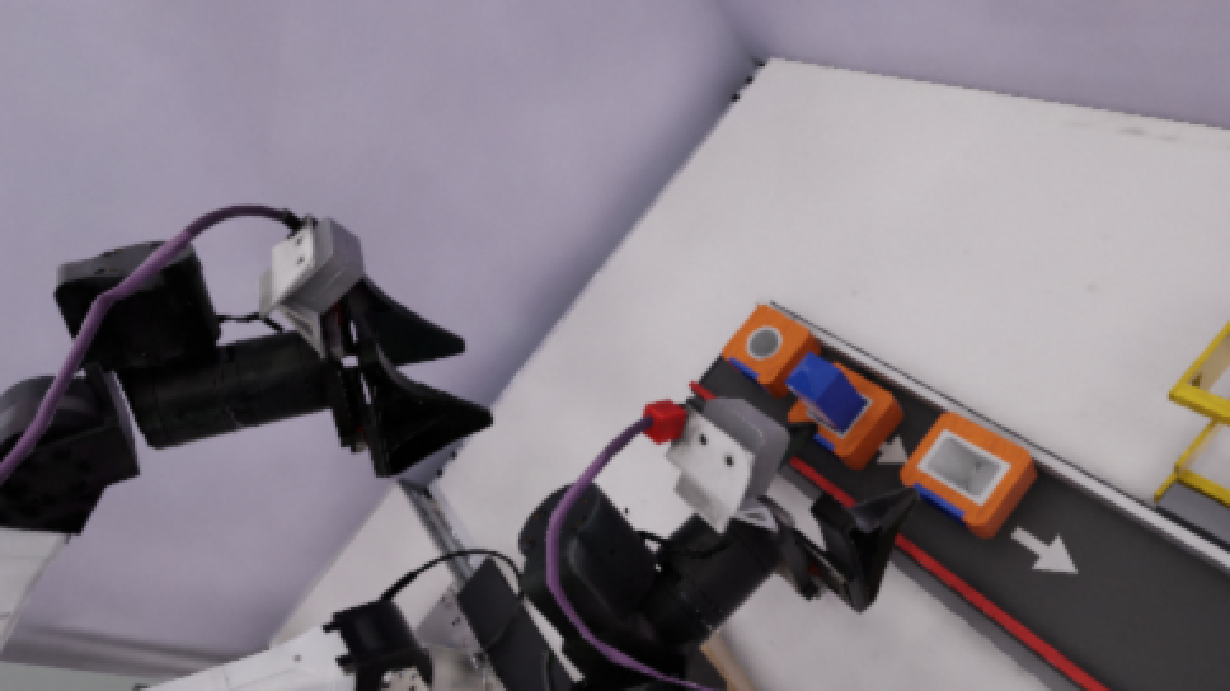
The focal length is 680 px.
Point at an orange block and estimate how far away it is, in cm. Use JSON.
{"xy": [964, 461], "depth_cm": 48.3}
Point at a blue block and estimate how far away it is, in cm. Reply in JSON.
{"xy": [829, 402], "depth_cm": 49.7}
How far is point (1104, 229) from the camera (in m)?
0.544
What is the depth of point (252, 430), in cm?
75.8
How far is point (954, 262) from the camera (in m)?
0.604
